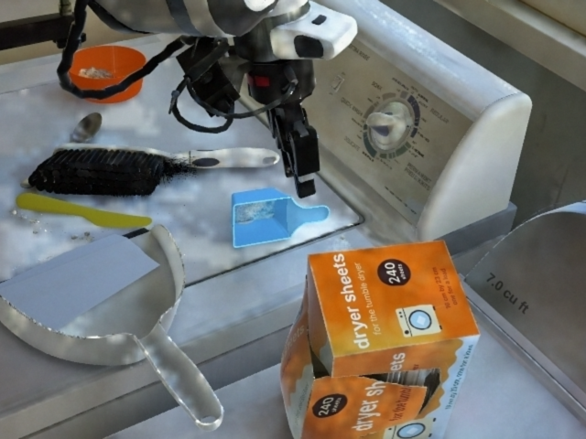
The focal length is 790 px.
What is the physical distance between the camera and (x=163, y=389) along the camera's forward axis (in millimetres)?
854

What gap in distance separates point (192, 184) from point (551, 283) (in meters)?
0.474

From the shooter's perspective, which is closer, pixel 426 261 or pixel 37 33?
pixel 426 261

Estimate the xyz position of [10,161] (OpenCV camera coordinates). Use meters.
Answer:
(-0.377, -0.078, 1.066)

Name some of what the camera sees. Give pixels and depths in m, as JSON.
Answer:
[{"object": "dustpan", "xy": [146, 307], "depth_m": 0.866}, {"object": "blue plastic scoop", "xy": [270, 226], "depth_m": 0.997}, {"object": "yellow plastic knife", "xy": [49, 203], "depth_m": 0.990}, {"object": "washer cycle dial", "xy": [387, 122], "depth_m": 0.988}, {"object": "pale blue-grey sheet", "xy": [93, 278], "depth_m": 0.894}]

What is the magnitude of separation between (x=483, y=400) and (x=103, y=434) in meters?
0.401

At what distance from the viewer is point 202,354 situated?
0.860 m

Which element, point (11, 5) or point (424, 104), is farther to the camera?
point (11, 5)

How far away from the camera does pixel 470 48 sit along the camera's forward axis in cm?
126.3

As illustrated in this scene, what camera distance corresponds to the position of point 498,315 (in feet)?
2.867

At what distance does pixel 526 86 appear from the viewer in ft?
3.878

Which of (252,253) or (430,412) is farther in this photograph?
(252,253)

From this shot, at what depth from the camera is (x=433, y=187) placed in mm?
957

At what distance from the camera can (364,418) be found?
68.9 centimetres

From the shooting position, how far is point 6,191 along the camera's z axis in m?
1.017

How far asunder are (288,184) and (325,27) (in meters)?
0.311

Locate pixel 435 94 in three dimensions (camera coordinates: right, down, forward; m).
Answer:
(0.178, -0.156, 0.984)

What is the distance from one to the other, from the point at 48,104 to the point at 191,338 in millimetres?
521
